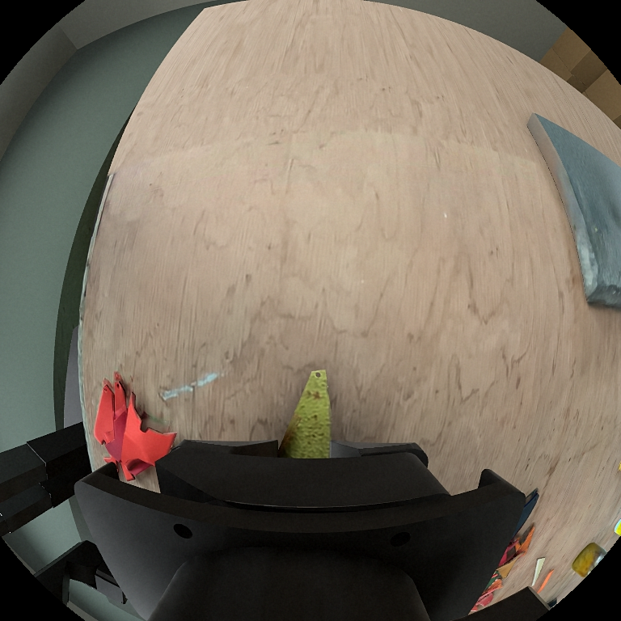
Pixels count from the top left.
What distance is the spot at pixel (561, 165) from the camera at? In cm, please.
14.7 centimeters
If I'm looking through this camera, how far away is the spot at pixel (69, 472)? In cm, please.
35.7 centimeters
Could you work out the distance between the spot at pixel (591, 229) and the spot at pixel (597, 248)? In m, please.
0.020 meters
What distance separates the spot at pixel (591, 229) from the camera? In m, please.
0.141 meters
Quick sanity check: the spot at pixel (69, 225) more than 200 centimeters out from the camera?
No
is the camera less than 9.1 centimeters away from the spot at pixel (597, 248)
No
